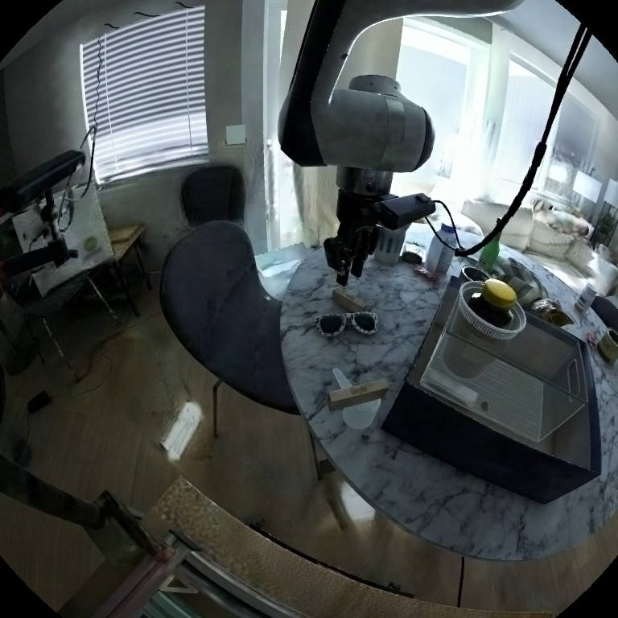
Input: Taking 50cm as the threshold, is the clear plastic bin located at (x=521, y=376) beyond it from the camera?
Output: no
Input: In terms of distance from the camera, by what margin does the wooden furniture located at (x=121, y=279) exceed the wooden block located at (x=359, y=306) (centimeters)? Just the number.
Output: 87.1
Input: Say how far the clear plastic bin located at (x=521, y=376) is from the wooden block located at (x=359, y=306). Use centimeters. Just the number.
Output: 31.3
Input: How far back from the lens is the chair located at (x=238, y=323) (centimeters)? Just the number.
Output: 87.7
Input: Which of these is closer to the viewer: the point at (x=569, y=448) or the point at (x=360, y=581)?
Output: point at (x=569, y=448)
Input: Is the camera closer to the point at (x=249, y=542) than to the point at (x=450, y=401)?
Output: yes
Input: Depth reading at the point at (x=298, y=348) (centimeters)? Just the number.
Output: 45.9
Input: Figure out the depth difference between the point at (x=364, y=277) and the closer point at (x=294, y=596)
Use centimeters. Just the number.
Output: 44.1
